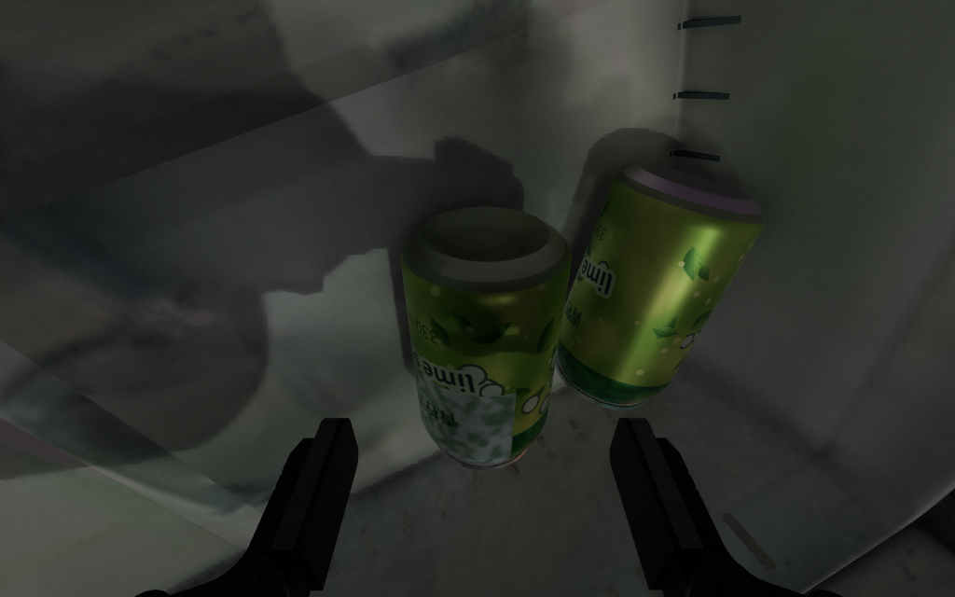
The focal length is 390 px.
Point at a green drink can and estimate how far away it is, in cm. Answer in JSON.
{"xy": [501, 295], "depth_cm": 12.7}
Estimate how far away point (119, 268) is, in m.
0.141
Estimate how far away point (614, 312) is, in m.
0.180
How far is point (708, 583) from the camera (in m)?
0.079
